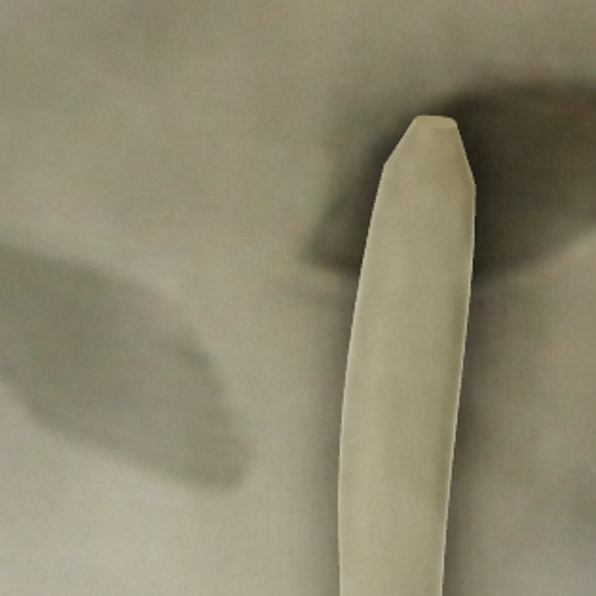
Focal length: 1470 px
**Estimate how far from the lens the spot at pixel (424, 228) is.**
The spot at pixel (424, 228) has a depth from the camera of 4 inches.

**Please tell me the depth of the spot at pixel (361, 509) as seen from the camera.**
The range from the camera to the spot at pixel (361, 509) is 4 inches.

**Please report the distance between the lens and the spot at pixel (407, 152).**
The range from the camera to the spot at pixel (407, 152) is 4 inches.

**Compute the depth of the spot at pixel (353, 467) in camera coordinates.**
The camera depth at the spot at pixel (353, 467) is 4 inches.

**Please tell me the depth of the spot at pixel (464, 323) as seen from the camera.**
The spot at pixel (464, 323) sits 4 inches from the camera.

